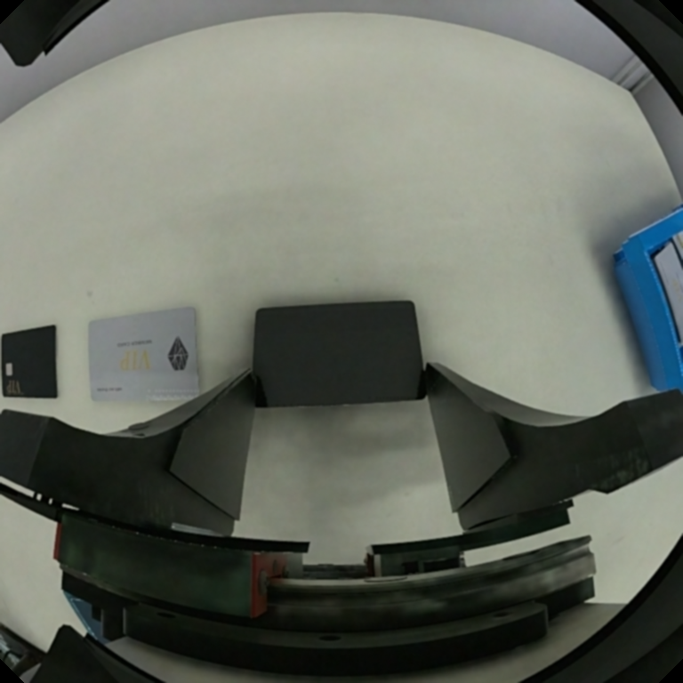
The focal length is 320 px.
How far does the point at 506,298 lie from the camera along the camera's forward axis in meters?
0.185

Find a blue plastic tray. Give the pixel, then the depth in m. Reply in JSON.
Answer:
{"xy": [654, 320], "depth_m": 0.147}

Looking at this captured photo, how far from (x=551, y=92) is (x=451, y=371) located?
326mm

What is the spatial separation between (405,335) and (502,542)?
0.111 m

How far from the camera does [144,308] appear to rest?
0.573 ft

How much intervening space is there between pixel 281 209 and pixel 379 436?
146mm

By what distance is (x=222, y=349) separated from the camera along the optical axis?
6.89 inches

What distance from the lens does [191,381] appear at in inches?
6.72

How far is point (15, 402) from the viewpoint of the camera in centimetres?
16.3

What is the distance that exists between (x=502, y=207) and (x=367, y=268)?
109mm

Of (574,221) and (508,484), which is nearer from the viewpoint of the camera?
(508,484)

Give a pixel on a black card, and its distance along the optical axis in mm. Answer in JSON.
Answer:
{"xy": [341, 371], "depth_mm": 156}

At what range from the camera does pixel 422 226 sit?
0.186 meters

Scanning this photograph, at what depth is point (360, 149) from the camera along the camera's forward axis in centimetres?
18.9

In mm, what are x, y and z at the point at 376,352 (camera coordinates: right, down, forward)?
(17, 6, 159)

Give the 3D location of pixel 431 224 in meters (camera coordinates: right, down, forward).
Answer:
(0.056, -0.073, 0.186)

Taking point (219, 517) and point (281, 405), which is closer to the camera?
point (219, 517)

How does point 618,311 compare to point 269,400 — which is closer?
point 269,400

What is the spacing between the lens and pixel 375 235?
184mm
